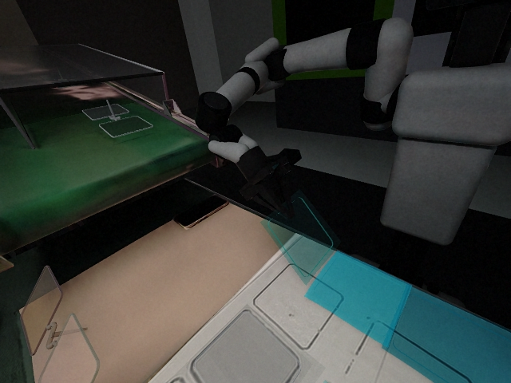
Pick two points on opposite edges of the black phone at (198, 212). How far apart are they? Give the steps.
Physical size ~ 15.7 cm
Opposite edges: (178, 224), (225, 198)
Size in pixels = sqrt((225 - 178)**2 + (224 - 198)**2) = 54 px
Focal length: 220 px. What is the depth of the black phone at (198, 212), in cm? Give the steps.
Distance from the camera = focal length * physical size / size in pixels = 220 * 15.7 / 54 = 64.0 cm
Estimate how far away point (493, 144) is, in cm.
39.9
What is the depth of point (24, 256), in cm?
57.3
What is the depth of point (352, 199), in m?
1.88
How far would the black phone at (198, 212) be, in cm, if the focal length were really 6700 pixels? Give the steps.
Distance from the camera = focal length * physical size / size in pixels = 6700 * 15.7 / 54 = 1948.0 cm
